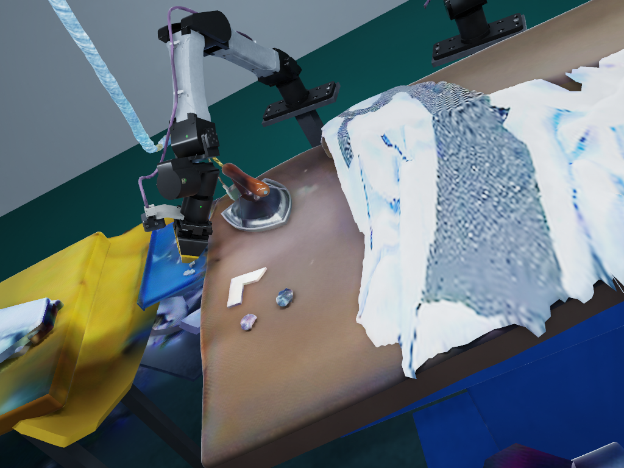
Operator: How far would I have to move to get from the white block at (234, 296) to the iron at (264, 203) in a straight line? A rough figure will do. Reply in plain English.
Robot: 23 cm
Operator: Please tell me the depth of the iron at (264, 203) as seen from the camera. A rough figure will do. Reply in plain English.
Robot: Roughly 125 cm from the viewpoint.
Operator: Estimate, in the real 3D scene, the distance from the point at (143, 340) to the point at (421, 165). A rough figure will do. Reply in plain English.
Robot: That's roughly 65 cm.
Operator: What is the distance between the camera and the point at (179, 443)? A rough figure will do. Reply in plain English.
Robot: Somewhere near 166 cm.
Operator: In this picture, how far from the camera is the white block at (234, 296)? A rough figure will do. Reply in plain English.
Robot: Maybe 111 cm.
Operator: Work out how far the point at (478, 63) is from the point at (43, 426). A rough figure will do. Reply in plain English.
Robot: I'd say 102 cm.
Operator: Give the depth of the point at (200, 368) relative to the camera. A rough figure will do. Reply in plain English.
Robot: Looks like 155 cm.
Operator: Please compare the point at (143, 340) and the point at (421, 165) and say which is nearer to the camera. Reply in plain English.
Robot: The point at (421, 165).
